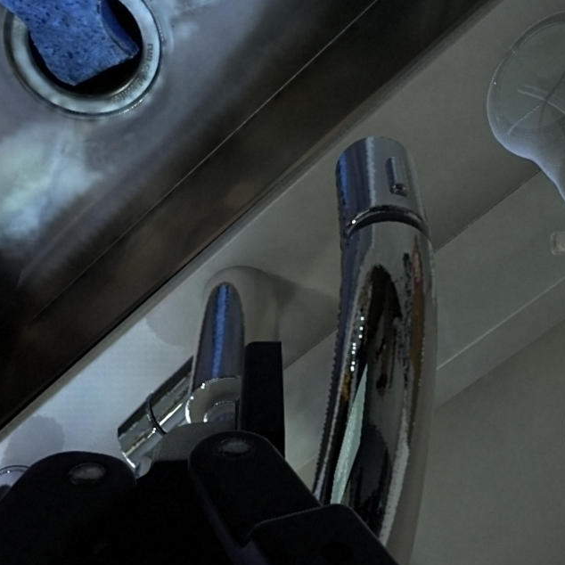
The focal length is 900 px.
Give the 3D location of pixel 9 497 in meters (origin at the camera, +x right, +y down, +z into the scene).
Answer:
(-0.032, 0.025, 0.107)

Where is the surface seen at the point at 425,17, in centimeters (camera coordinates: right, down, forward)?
(9.0, -16.7, 55.6)

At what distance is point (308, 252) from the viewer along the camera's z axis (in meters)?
0.59

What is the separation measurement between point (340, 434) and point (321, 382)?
1.204 ft

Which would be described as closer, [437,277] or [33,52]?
[437,277]

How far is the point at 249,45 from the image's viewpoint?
26.63 inches

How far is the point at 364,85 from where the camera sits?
0.56 meters

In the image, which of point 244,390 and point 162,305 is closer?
point 244,390

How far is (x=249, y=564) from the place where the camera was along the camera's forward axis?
97 millimetres

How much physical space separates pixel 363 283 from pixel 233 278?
1.107 feet

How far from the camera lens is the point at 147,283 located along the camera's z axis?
2.065ft

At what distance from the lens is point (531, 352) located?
49.2 centimetres

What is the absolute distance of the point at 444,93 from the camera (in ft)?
1.72

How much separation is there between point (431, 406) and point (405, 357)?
15mm

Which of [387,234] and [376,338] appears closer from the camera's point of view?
[376,338]

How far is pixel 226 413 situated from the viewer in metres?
0.49

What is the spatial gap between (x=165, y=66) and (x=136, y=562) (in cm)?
62.1
